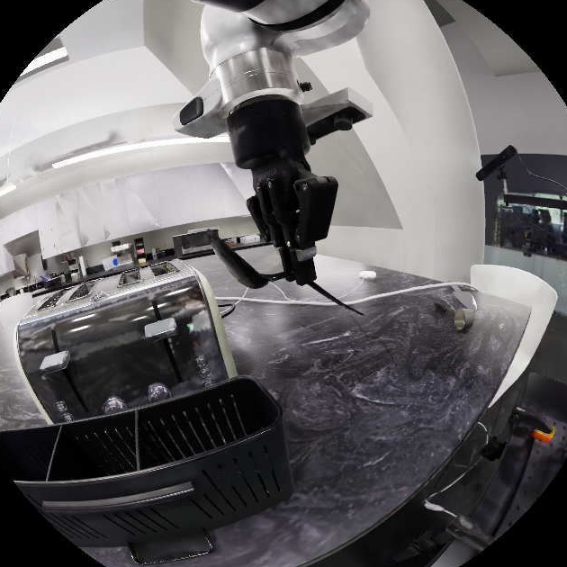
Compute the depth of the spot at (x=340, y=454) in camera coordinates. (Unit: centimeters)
18.3 centimeters.

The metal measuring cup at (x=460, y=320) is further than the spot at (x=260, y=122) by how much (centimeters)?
21.6 centimeters.

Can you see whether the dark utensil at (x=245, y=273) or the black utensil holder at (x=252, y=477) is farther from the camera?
The dark utensil.

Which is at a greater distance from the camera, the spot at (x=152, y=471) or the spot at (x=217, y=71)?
The spot at (x=217, y=71).

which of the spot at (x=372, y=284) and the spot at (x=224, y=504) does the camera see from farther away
The spot at (x=372, y=284).

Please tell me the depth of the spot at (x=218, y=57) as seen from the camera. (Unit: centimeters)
13.2 centimeters.

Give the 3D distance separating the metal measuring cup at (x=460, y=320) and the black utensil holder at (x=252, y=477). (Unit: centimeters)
46.4 centimeters.

